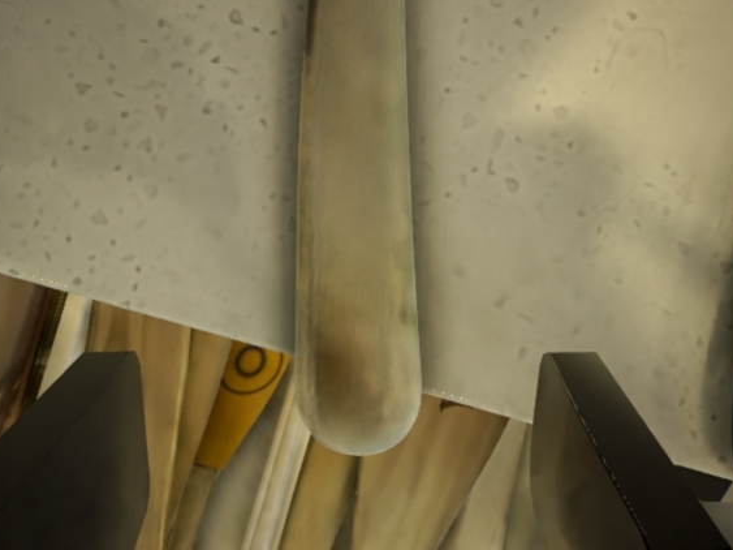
the surface at (651,158) L-R distance from jaws	Right 6.8 cm.
offset to the surface at (676,8), gripper frame	Right 7.4 cm, up 5.6 cm, forward 9.4 cm.
end effector tip to the surface at (242,187) distance	8.8 cm.
tool tip to the wooden utensil at (358,14) along axis	7.9 cm.
